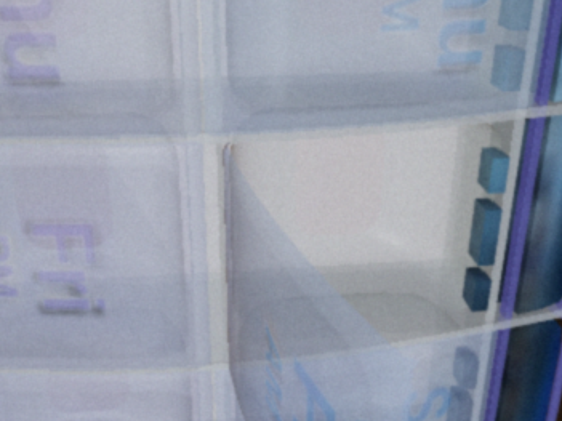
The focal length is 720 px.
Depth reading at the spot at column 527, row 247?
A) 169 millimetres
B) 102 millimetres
B
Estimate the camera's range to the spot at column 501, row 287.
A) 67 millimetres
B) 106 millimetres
B
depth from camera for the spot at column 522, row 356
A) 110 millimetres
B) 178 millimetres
A
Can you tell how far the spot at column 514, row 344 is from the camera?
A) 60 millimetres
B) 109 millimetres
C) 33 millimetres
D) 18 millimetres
B
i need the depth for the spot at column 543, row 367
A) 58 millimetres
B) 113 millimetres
B
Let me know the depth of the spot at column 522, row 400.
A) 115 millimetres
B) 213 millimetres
A
